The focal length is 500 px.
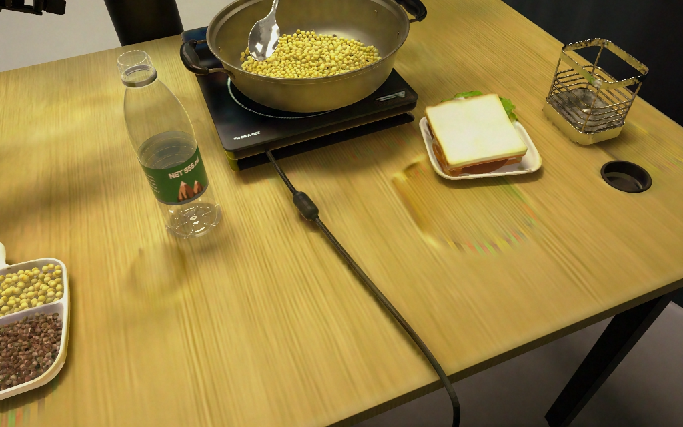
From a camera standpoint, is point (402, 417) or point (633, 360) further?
point (633, 360)

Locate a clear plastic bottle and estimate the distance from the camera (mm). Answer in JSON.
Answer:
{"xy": [174, 157], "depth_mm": 515}

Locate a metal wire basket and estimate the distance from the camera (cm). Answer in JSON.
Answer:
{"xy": [584, 107], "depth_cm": 74.6}

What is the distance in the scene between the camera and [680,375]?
1240 mm

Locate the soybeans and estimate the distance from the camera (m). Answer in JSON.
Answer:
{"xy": [40, 278], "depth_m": 0.555}

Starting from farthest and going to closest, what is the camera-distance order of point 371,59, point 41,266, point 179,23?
point 179,23, point 371,59, point 41,266

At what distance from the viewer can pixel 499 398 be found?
1215 millimetres

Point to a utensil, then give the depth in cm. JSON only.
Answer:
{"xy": [262, 51], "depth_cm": 51.9}

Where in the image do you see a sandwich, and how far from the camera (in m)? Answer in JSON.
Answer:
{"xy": [489, 145], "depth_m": 0.650}

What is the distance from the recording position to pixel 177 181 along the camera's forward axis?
53.7 centimetres

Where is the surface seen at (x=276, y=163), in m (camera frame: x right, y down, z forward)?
(-0.084, -0.064, 0.644)

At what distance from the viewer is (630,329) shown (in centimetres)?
81.6

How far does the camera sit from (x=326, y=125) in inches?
26.33

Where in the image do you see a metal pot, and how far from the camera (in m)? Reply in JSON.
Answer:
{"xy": [349, 24], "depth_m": 0.797}

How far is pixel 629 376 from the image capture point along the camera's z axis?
48.89 inches

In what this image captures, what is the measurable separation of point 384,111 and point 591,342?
38.68 inches

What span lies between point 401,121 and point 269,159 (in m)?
0.205

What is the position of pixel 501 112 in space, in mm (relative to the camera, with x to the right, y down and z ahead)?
(221, -139, 687)

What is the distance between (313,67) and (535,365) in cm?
96.5

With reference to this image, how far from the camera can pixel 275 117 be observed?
682mm

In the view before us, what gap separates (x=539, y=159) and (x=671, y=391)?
92.3 centimetres

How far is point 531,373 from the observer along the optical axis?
4.122 ft

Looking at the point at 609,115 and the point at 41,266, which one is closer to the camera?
the point at 41,266
